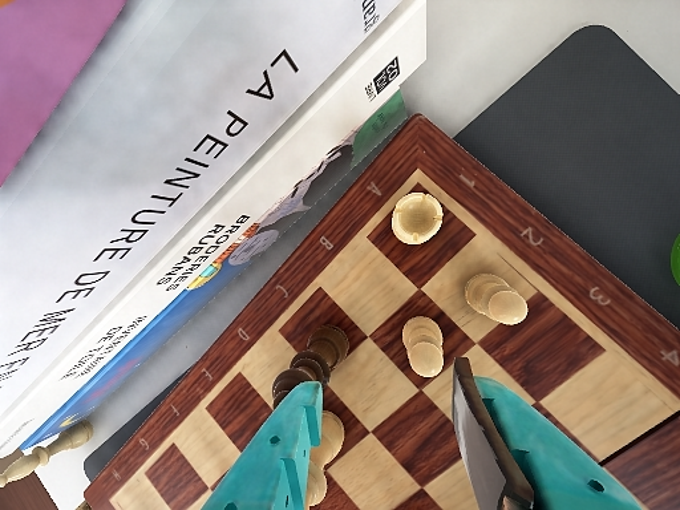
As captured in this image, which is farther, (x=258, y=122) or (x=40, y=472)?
(x=40, y=472)

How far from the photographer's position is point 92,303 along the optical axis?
9.1cm

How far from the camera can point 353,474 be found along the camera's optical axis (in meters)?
0.124

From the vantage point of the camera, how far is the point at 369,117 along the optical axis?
10.9 cm

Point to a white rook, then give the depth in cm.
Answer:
(409, 219), 8.1 cm

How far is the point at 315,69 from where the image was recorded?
69 mm

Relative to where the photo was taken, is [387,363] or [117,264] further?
[387,363]

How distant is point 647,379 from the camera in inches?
3.80

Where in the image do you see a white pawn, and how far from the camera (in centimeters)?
[501,303], 8.0 centimeters

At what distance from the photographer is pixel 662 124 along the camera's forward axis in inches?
4.39

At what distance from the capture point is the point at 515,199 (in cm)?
10.2

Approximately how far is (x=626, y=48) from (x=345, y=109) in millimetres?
123

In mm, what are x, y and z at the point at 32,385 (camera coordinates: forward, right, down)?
(120, -135, 58)

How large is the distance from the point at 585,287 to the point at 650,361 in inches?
1.30

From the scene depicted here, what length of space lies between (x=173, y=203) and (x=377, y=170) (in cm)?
7.6

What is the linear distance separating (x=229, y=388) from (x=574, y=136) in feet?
0.654

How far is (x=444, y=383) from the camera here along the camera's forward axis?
4.44 inches

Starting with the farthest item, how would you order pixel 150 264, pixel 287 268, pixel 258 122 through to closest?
pixel 287 268 > pixel 150 264 > pixel 258 122

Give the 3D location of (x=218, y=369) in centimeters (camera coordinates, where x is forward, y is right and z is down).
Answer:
(13.8, -6.2, 5.9)
